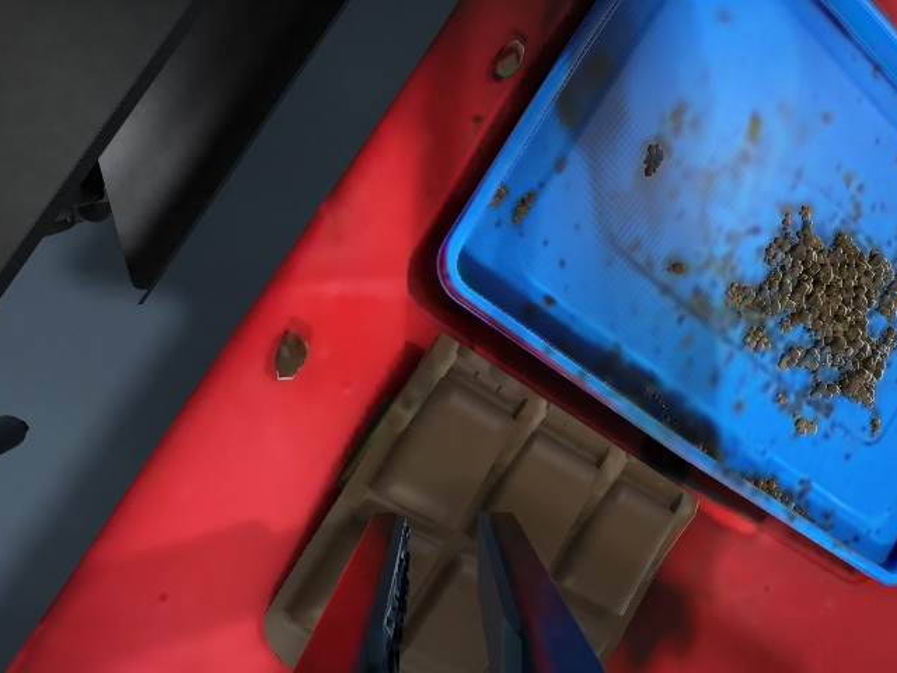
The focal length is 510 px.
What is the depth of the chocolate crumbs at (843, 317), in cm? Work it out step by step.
Real span ≈ 2.5 cm
Opposite edges: (832, 349), (854, 286)
Span in pixels = √((854 - 832)² + (349 - 286)²) = 67 px
Depth = focal length × real span / span in pixels = 510 × 2.5 / 67 = 19.0 cm
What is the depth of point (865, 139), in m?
0.188
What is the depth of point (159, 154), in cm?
30.2
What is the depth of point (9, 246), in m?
0.158
